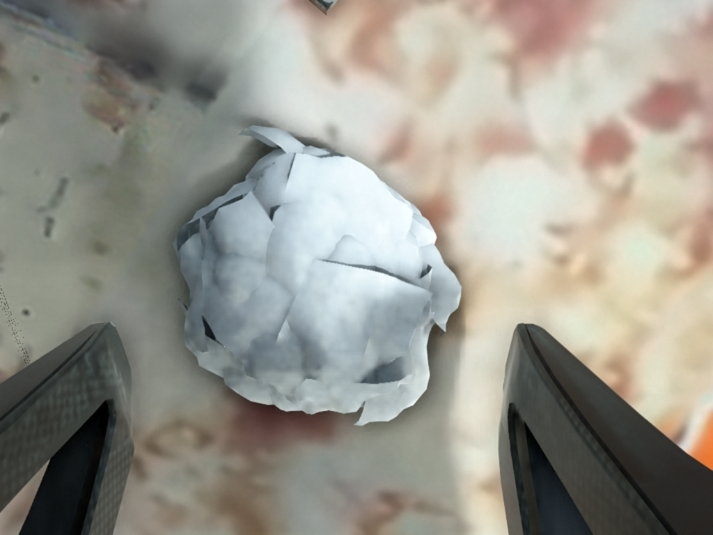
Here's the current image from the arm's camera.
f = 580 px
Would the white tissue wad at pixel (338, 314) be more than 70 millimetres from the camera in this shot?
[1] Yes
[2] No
1
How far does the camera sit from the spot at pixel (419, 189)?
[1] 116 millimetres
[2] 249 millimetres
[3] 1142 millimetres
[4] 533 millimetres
1
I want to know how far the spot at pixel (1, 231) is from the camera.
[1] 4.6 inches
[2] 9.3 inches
1
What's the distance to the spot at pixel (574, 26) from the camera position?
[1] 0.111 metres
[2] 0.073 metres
1
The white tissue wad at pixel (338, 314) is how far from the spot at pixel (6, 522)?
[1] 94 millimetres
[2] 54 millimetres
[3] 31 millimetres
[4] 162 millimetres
1
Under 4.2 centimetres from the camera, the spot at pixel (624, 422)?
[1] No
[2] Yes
1
